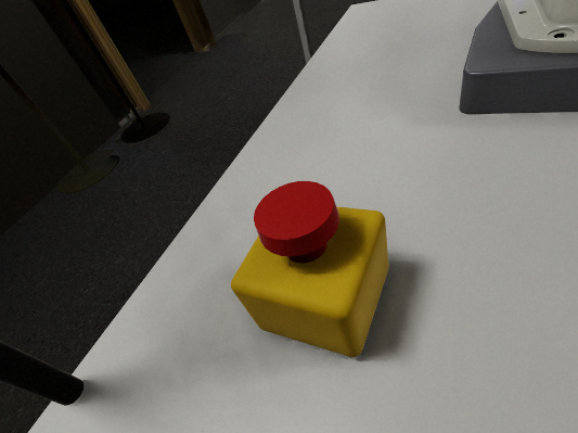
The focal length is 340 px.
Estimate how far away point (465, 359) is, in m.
0.179
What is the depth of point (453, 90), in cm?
33.5
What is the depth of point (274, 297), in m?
0.171
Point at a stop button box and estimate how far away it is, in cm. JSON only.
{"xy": [293, 263], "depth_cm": 17.9}
